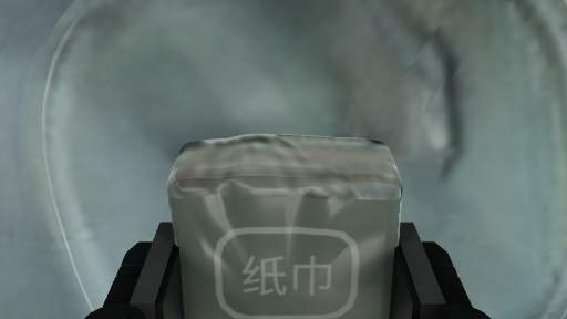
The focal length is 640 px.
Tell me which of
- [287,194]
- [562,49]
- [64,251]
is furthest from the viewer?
[64,251]

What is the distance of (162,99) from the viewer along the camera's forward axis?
18.4 cm

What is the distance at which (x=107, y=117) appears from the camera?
0.187 meters

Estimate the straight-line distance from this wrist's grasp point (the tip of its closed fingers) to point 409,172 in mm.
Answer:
52

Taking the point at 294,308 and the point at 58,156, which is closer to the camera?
the point at 294,308

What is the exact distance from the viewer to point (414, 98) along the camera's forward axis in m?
0.181

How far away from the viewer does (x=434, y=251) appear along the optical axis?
15.1 centimetres

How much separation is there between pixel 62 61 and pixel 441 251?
0.117m

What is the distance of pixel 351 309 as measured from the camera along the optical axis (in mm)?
152

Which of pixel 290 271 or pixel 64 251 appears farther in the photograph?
pixel 64 251

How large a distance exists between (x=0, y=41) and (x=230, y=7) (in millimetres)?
60

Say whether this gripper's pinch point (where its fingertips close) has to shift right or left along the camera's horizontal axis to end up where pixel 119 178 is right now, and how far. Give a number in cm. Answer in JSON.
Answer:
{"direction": "left", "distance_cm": 5.1}

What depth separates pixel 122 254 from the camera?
20.4 centimetres

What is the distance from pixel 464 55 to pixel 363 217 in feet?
0.208

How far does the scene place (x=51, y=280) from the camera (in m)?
0.204

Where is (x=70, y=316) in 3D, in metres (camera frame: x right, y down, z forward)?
(-0.071, 0.052, 0.210)

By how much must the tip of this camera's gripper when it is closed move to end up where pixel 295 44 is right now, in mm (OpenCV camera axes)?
(2, -58, 16)

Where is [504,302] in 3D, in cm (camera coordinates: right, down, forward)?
(7.2, 4.7, 20.7)

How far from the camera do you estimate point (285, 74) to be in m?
0.179

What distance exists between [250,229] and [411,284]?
37mm

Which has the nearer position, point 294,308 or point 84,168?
point 294,308

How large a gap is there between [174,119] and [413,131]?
70 millimetres

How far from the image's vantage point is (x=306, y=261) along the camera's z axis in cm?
14.6

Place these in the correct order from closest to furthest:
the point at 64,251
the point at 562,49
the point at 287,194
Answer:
the point at 287,194, the point at 562,49, the point at 64,251

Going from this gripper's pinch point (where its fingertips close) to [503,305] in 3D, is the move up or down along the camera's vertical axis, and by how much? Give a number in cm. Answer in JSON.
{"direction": "down", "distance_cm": 2.2}

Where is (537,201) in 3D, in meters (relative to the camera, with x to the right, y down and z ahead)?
(0.077, 0.013, 0.193)
